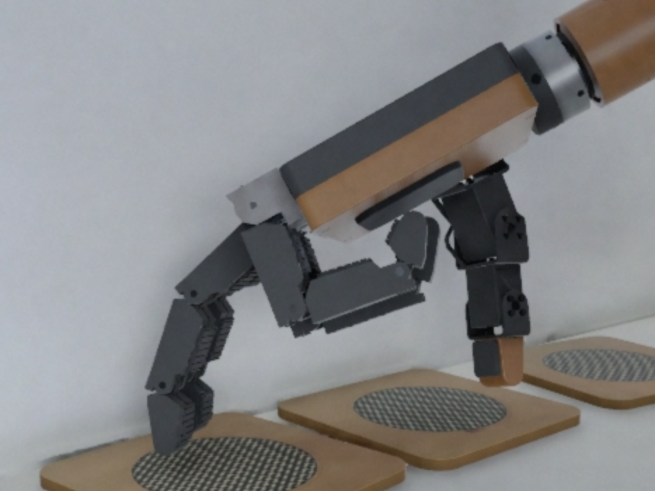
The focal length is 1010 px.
I want to know how far the wooden coaster near (279, 483) is from the camera.
528 mm.
Where along the depth axis is the spot at (355, 139), counting from the camera?
463 mm.
Which has more distance from the camera: the spot at (490, 121) or the spot at (94, 477)?
The spot at (94, 477).
